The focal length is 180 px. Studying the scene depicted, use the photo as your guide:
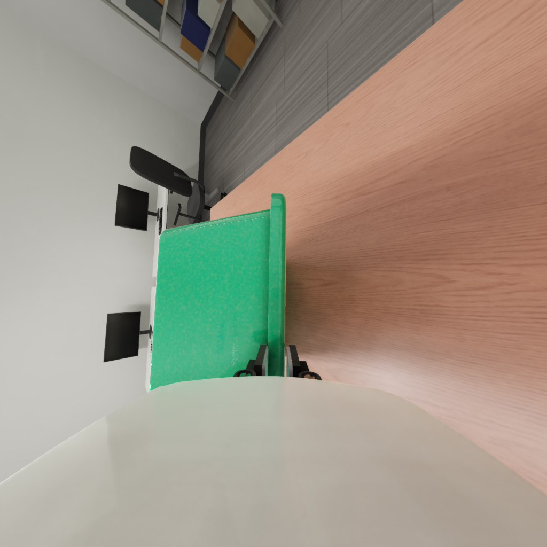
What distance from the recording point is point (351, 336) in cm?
37.8

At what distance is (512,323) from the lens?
226 mm

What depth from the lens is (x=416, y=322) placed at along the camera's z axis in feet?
0.975

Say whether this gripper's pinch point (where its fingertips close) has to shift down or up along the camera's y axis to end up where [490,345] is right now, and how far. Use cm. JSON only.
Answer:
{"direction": "down", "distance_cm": 2.4}

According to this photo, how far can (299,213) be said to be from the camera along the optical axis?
20.07 inches

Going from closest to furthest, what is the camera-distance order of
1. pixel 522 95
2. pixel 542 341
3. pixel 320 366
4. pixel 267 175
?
pixel 542 341 → pixel 522 95 → pixel 320 366 → pixel 267 175

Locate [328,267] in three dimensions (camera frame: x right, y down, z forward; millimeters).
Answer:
(133, -14, 429)

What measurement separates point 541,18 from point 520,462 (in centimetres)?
55.0

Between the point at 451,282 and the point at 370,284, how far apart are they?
114 mm

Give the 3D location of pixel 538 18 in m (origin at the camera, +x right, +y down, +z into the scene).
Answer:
(0.334, -0.322, 0.225)

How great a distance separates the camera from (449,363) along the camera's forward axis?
10.46 inches

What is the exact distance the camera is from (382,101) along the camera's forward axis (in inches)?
14.12

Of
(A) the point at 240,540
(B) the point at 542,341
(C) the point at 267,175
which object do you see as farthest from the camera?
(C) the point at 267,175

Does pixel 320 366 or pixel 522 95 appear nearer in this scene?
pixel 522 95

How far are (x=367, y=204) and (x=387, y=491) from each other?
423 millimetres

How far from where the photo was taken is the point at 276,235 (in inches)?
5.57

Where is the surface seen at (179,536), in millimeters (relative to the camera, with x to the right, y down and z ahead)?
(-12, 33, 22)

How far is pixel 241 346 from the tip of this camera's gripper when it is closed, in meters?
0.033

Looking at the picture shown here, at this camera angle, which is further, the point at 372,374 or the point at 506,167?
the point at 372,374

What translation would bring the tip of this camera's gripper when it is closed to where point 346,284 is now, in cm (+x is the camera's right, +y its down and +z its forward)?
(15.9, -4.7, 25.0)

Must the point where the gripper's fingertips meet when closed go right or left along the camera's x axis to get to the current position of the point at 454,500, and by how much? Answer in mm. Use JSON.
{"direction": "right", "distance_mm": 25}

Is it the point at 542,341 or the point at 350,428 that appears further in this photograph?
the point at 542,341

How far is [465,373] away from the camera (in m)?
0.253

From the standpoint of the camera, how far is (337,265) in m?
0.412

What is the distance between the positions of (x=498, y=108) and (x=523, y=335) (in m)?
0.304

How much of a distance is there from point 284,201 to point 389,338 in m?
0.324

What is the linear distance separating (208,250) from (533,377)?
0.401 meters
